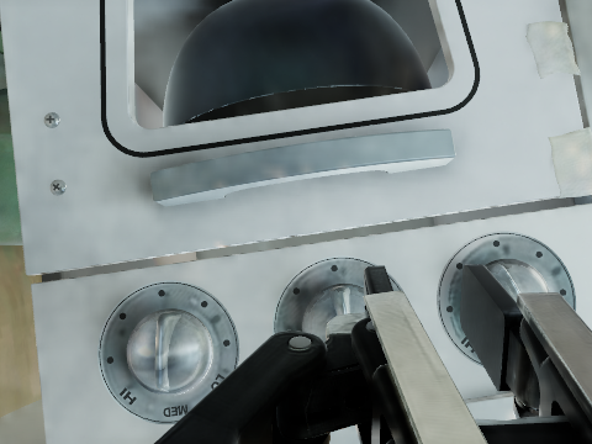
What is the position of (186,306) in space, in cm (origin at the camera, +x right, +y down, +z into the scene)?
(-4.7, 3.6, 23.5)

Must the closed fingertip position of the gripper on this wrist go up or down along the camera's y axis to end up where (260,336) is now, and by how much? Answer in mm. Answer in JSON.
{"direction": "down", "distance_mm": 27}

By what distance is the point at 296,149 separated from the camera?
20.8 centimetres

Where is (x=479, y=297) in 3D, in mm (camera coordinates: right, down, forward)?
(52, 21, 151)

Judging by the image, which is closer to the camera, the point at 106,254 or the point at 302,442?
the point at 302,442

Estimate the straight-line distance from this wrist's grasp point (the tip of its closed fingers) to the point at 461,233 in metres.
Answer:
0.073

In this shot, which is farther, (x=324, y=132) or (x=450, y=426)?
(x=324, y=132)

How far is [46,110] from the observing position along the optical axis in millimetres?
244

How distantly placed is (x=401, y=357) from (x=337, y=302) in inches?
4.74

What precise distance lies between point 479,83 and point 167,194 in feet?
0.471

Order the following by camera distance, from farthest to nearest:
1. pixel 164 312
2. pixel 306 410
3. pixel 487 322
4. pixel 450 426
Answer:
pixel 164 312
pixel 487 322
pixel 306 410
pixel 450 426

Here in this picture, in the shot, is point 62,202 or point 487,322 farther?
point 62,202

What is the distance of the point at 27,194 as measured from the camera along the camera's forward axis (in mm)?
241

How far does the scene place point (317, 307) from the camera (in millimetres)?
226

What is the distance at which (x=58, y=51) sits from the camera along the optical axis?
0.246 metres

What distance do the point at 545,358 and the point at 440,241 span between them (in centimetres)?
12.8

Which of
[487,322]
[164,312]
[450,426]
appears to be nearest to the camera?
[450,426]

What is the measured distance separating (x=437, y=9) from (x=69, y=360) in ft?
0.732

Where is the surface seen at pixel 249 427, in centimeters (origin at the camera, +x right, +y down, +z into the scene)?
(-0.8, 3.7, 9.7)

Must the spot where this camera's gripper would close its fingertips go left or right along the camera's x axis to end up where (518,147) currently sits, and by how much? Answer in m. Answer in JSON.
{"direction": "right", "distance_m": 0.058}

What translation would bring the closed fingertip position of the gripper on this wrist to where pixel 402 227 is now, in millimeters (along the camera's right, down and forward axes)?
(65, -17, 357)

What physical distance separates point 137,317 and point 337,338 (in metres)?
0.131

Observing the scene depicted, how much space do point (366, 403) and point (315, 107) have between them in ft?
0.492

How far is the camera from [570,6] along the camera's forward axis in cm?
24.1

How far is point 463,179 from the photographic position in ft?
0.768

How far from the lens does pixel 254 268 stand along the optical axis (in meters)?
0.236

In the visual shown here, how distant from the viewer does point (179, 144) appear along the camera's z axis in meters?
0.240
